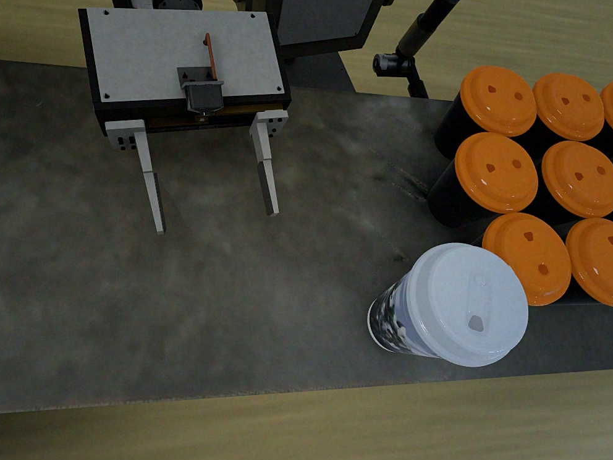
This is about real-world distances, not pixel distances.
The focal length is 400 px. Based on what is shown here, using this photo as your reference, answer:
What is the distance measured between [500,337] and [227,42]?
0.307m

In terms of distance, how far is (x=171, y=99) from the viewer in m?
0.302

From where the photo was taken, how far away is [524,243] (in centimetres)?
36.5

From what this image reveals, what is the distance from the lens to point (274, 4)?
833 millimetres

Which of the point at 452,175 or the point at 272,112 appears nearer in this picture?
the point at 272,112

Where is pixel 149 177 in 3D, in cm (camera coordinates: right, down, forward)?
(-11.9, -4.0, 30.1)

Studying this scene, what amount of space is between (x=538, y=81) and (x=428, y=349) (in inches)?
13.81

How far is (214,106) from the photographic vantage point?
0.937 feet

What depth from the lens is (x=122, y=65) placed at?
295mm

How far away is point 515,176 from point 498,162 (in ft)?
0.066

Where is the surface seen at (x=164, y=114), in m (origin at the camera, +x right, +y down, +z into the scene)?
(-0.112, -0.091, 0.311)

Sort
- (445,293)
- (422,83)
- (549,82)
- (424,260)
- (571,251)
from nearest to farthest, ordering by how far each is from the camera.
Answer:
(445,293)
(424,260)
(571,251)
(549,82)
(422,83)

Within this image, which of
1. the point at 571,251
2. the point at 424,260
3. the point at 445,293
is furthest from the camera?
the point at 571,251

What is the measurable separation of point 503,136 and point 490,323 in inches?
8.95

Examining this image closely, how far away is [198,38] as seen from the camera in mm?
319

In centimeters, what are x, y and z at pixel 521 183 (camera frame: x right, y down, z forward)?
(21.0, -4.5, 38.9)

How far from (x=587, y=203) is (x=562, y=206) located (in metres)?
0.021

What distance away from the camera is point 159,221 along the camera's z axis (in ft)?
0.975

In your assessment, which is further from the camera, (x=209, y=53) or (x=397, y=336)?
(x=397, y=336)

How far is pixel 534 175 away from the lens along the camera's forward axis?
394 mm

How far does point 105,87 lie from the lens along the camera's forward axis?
28.8 cm

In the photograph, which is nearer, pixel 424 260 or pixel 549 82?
pixel 424 260

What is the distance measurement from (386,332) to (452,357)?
0.086 metres
